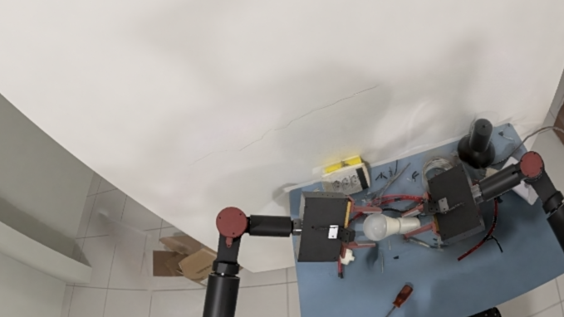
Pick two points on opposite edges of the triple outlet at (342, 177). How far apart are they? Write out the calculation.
Physical size ≈ 12.0 cm
Edge pixels: (322, 184), (367, 170)
Size in pixels = √((367 − 322)² + (184 − 170)²) = 47 px
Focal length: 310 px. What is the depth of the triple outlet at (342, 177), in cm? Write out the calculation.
Distance = focal length × physical size ÷ size in pixels = 310 × 12.0 ÷ 47 = 79.1 cm
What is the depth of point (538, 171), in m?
0.364
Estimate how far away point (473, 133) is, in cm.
60.0
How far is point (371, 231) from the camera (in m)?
0.567
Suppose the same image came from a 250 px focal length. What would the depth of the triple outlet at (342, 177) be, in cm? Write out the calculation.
Distance = focal length × physical size ÷ size in pixels = 250 × 12.0 ÷ 47 = 63.8 cm
